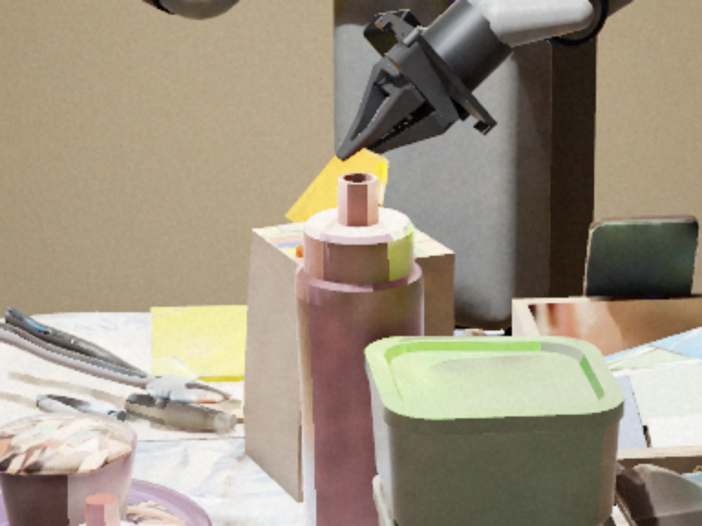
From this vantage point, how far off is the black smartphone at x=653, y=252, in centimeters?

234 cm

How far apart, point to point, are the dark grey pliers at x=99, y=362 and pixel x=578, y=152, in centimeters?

64 cm

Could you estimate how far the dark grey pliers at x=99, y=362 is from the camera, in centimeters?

236 cm

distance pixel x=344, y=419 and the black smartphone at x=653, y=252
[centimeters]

36 cm

